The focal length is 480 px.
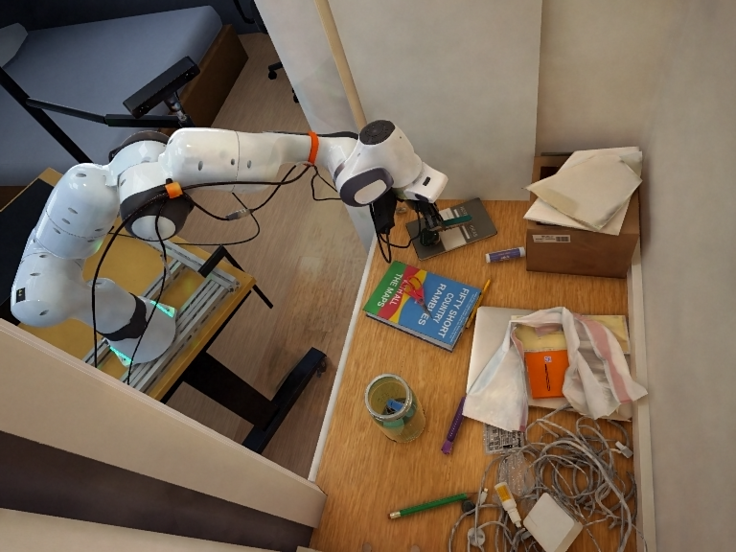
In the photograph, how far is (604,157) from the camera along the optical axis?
1031mm

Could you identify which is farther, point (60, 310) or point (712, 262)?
point (60, 310)

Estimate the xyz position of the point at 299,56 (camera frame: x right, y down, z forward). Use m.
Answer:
(-0.143, -0.460, 1.002)

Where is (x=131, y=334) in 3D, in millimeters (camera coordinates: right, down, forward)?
(-564, 141, 1144)

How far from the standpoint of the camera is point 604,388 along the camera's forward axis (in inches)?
34.85

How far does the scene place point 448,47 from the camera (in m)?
0.927

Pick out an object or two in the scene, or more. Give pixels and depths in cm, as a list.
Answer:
- green jar (417, 419): 92.4 cm
- brown cardboard box (610, 250): 99.1 cm
- silver laptop (483, 339): 105.3 cm
- colourful book (441, 295): 112.0 cm
- white power adapter (540, 524): 82.3 cm

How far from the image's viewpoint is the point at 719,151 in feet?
1.995

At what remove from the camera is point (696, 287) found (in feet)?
2.159

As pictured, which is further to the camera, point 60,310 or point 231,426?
point 231,426

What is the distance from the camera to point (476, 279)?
45.59 inches

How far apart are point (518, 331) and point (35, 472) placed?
34.79 inches

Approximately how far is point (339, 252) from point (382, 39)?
1.370 meters

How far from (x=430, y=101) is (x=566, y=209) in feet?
1.214

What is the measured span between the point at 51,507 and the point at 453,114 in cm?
97.2

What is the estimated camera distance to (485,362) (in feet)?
3.358

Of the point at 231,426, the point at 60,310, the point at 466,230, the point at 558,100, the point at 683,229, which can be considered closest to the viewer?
the point at 683,229

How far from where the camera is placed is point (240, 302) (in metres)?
1.367
